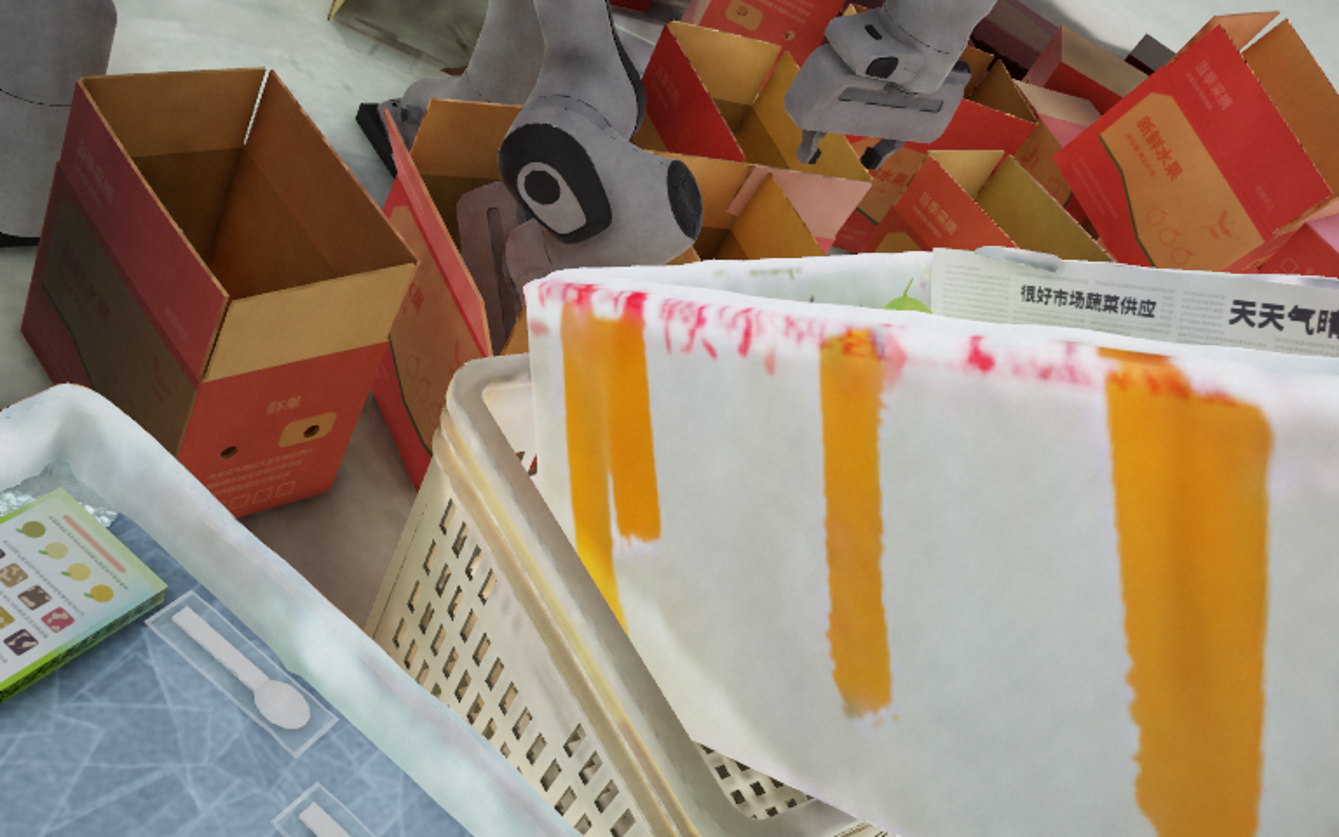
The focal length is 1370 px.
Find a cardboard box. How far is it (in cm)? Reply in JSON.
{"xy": [292, 244], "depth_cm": 119.8}
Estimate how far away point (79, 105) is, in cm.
105.5
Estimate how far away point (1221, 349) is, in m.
0.584
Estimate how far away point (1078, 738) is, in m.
0.653
